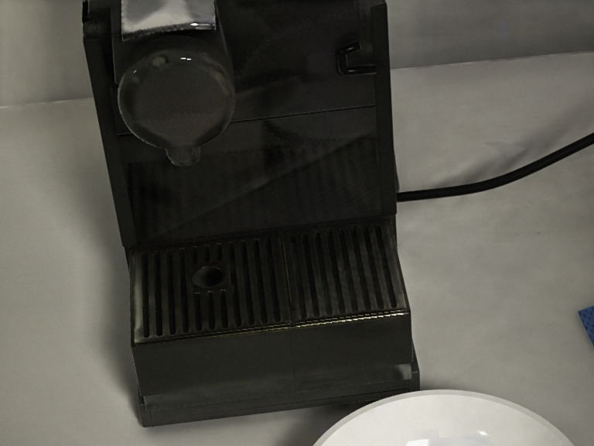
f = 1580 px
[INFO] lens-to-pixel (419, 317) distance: 101.7 centimeters
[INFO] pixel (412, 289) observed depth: 103.7 centimeters
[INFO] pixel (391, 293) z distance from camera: 93.4 centimeters
